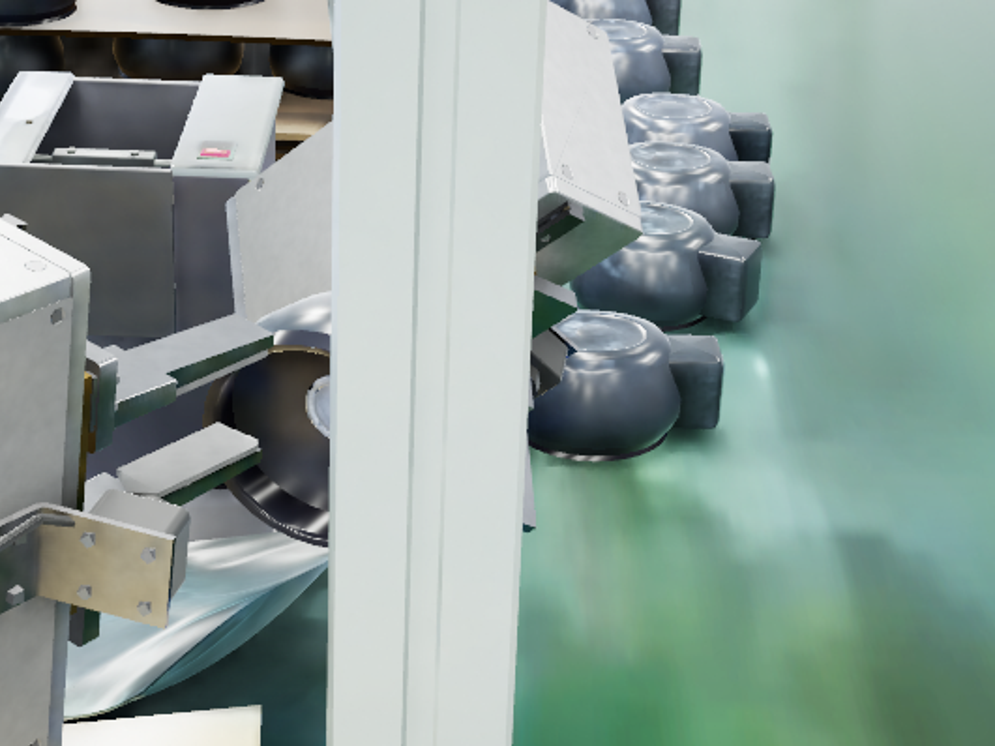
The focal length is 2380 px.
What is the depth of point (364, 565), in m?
0.516
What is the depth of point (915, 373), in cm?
119.2
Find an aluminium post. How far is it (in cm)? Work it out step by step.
Pixel: (426, 625)
Edges: (330, 373), (528, 375)
Apparent size = √((528 − 330)² + (375 − 373)²) = 198 px
Physical size ≈ 4.1 cm
Depth = focal length × physical size ÷ apparent size = 2380 × 4.1 ÷ 198 = 49.3 cm
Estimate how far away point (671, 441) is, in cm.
111.2
